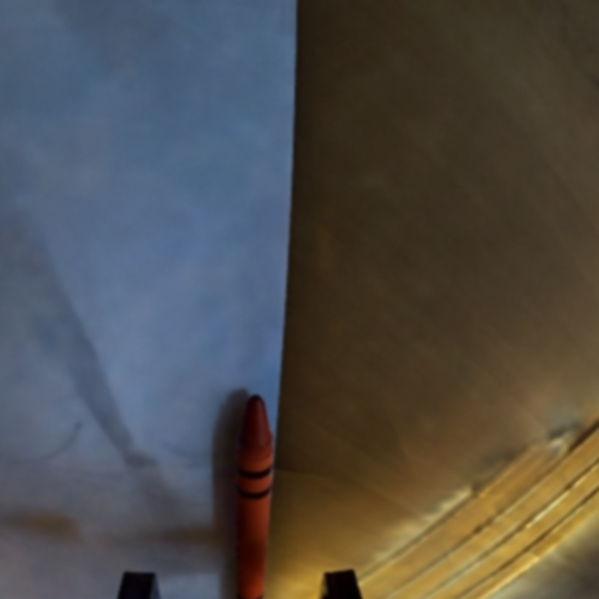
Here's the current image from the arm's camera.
Q1. Which of the red crayon at (255, 498) and point (55, 77) is the camera farther from? Answer in JSON.
A1. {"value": "red crayon at (255, 498)"}

Q2. Which of point (278, 305) and point (92, 44) is the camera farther from? Answer in JSON.
A2. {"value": "point (278, 305)"}

Q3. Which of point (225, 118) and point (215, 586) is the camera farther from? Answer in JSON.
A3. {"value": "point (215, 586)"}

Q4. Estimate how far from the lens point (60, 328) is. (Unit: centimetres) Round it. Answer in JSON.
A4. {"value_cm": 9}

Q5. Roughly how far is point (60, 328) from point (153, 421) in the actual scene in centimetres? Round it. Answer in JSON.
A5. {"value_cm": 3}

